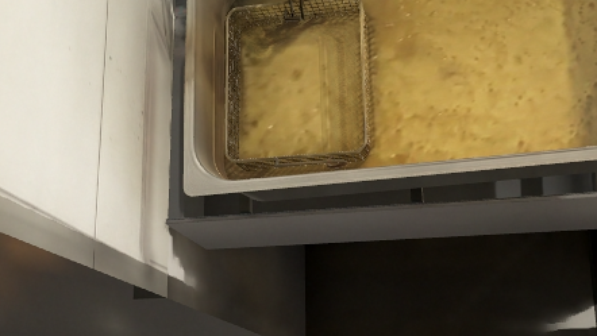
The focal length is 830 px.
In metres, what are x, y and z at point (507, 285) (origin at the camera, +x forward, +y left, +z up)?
(1.888, -0.468, -0.265)

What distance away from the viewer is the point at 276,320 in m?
1.686

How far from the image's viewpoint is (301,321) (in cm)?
192.3

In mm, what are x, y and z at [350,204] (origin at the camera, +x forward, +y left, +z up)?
(1162, -72, -51)

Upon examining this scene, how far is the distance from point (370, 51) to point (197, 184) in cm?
27.8

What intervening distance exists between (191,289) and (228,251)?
0.205m

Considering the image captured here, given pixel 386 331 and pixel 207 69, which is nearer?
pixel 207 69

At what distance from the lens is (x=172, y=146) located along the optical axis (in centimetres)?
115.6

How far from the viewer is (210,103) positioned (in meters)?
1.033

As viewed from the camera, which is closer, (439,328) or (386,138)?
(386,138)

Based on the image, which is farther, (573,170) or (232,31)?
(232,31)

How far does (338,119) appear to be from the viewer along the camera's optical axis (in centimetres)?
103.3

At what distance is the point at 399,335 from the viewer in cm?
190.7

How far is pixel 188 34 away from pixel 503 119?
1.276 feet

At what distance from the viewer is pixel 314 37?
3.520ft

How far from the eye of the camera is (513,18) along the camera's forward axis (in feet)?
3.332

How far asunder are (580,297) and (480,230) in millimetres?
801

